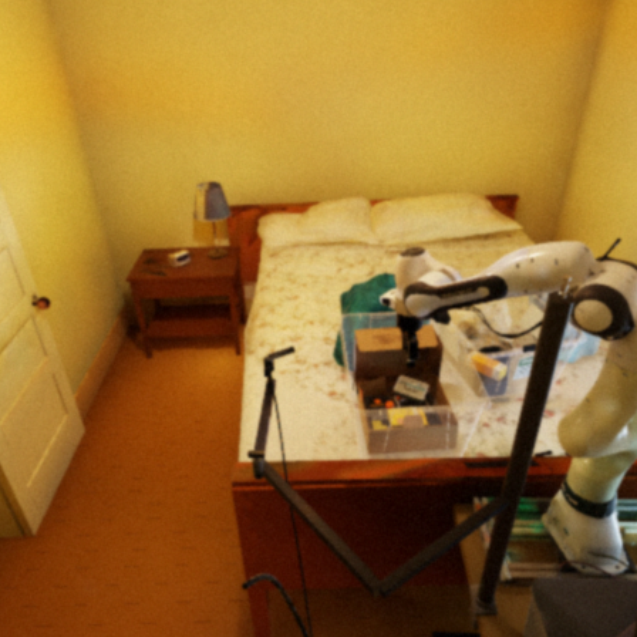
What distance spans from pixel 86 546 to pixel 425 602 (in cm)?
144.6

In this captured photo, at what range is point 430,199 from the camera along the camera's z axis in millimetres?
3127

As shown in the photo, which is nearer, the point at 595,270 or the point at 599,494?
the point at 595,270

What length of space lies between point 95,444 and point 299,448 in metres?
1.594

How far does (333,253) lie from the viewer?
2.948 meters

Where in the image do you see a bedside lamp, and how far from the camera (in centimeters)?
(206, 211), 314.4 centimeters

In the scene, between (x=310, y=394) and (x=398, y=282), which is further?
(x=310, y=394)

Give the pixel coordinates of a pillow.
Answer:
(417,212)

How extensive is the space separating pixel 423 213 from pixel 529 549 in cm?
199.6

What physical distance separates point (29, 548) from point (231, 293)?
5.506 feet

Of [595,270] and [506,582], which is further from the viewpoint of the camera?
[506,582]

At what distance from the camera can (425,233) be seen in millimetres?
2984

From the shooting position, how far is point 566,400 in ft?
6.147

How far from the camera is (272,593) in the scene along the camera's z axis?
6.811 ft

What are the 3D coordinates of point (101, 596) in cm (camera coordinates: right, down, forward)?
(-86.7, 110.9, 206.8)

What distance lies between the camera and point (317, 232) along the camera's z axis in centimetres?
301.4

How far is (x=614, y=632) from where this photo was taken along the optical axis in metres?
1.039

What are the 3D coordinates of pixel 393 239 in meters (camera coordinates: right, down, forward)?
(0.412, -0.440, 2.978)

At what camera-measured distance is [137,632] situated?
194.9cm
